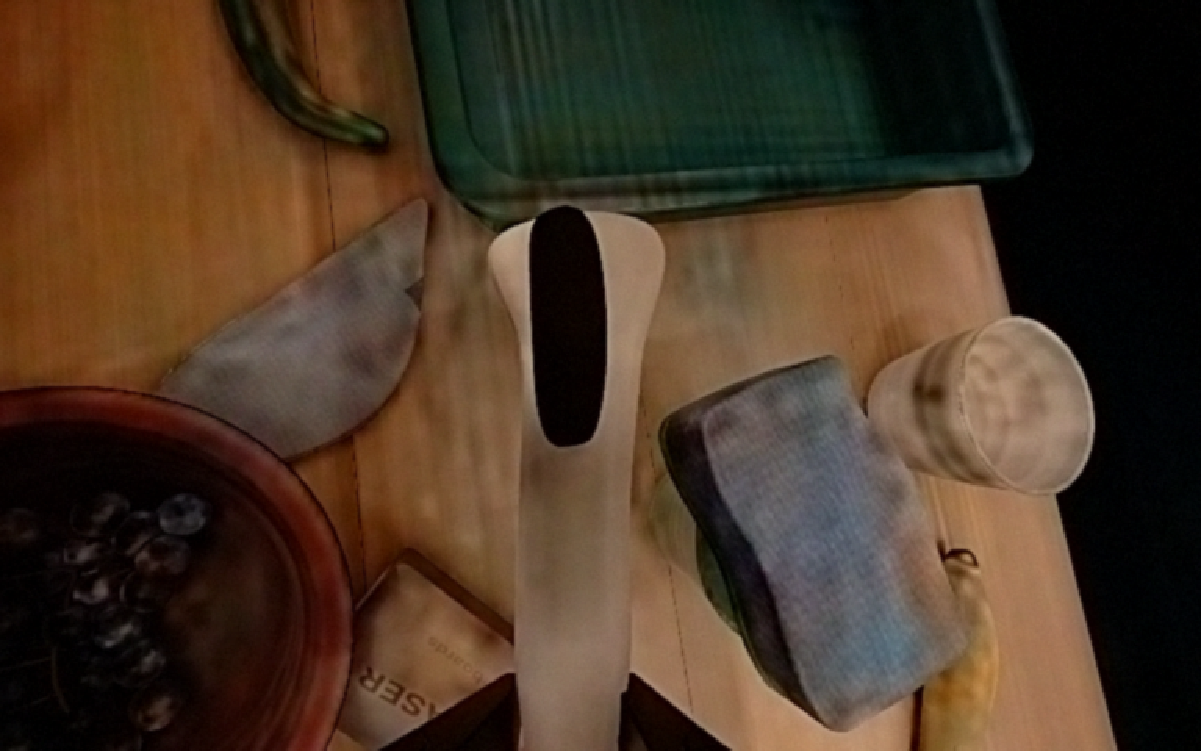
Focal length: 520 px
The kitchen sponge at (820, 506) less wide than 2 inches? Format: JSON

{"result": false}

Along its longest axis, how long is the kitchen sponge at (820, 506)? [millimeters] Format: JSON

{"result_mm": 117}

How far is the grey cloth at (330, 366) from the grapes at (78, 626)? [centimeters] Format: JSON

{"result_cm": 12.6}

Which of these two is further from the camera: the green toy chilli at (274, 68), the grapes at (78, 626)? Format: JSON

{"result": "green toy chilli"}

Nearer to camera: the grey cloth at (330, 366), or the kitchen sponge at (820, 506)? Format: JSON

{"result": "kitchen sponge"}

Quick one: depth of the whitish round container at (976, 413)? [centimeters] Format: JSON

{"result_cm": 33.9}

